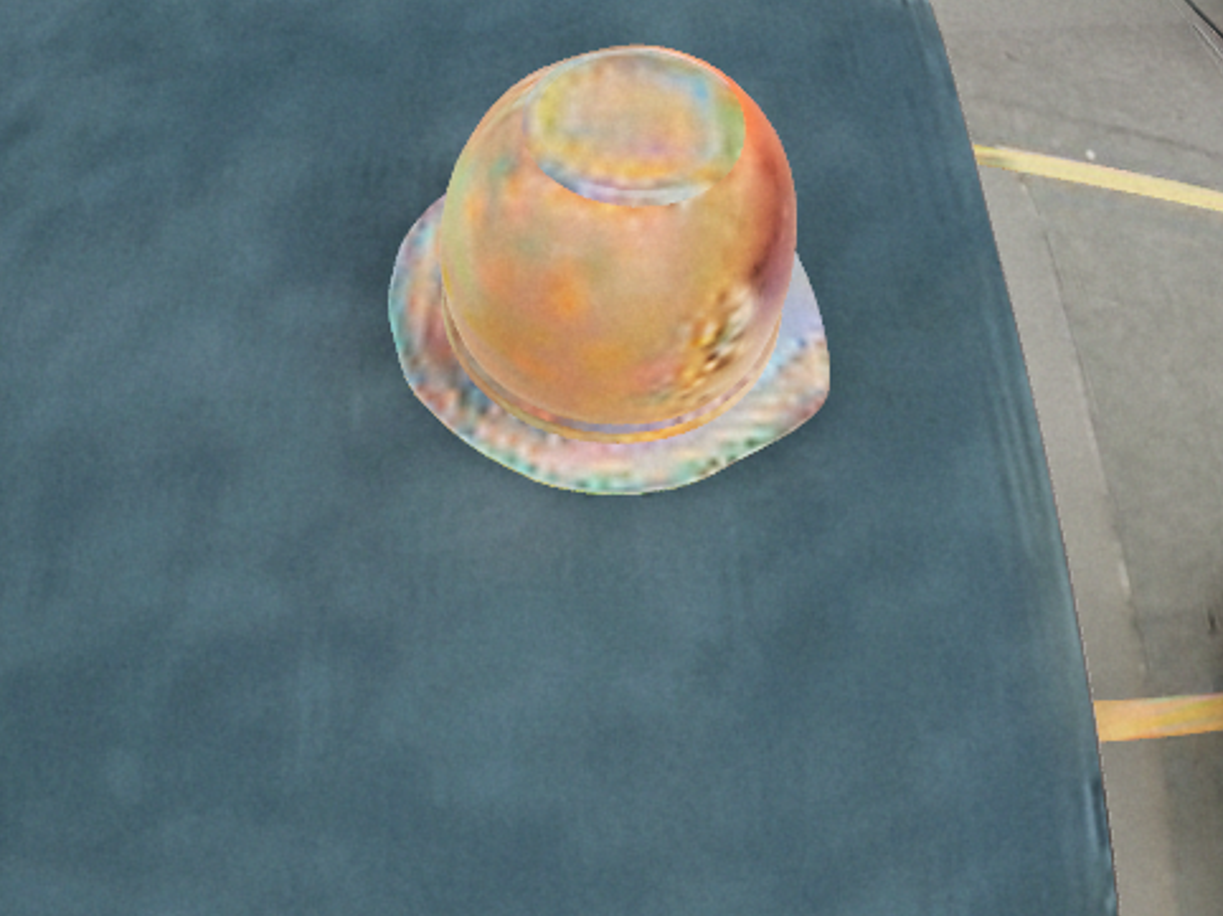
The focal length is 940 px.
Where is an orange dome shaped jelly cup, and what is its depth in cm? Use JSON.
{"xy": [668, 232], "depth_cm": 14.7}
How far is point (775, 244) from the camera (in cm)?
16.2
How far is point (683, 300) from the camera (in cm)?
15.3
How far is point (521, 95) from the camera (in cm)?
15.4
